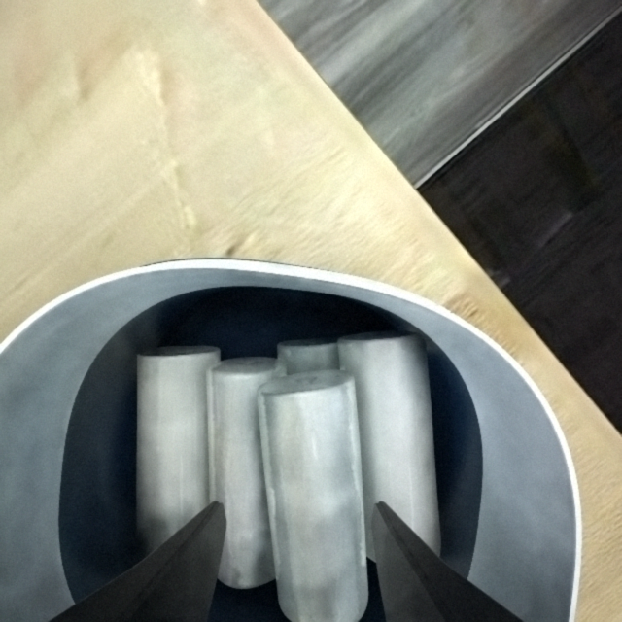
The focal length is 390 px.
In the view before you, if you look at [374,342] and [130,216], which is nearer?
[374,342]

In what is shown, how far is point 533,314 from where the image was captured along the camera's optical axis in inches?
41.29

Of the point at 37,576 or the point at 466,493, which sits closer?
the point at 37,576

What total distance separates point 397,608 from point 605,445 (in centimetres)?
16.0

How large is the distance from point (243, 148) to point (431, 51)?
3.618 ft

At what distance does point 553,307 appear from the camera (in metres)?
1.049

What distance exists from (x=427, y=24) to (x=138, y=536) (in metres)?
1.270

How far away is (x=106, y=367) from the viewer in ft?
0.423

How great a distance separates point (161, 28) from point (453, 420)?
0.690 feet

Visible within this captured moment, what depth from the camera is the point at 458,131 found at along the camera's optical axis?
103.0 centimetres

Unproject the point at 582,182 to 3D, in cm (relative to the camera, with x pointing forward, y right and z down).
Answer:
(103.9, 73.3, -34.7)

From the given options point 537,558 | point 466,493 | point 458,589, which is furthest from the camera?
point 466,493

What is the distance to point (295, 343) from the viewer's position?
0.525 ft

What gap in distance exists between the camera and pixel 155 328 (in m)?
0.151

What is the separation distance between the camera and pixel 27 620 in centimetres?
10.0

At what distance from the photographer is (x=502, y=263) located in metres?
1.043

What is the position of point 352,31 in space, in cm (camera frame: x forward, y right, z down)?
(101.8, 10.9, -73.9)
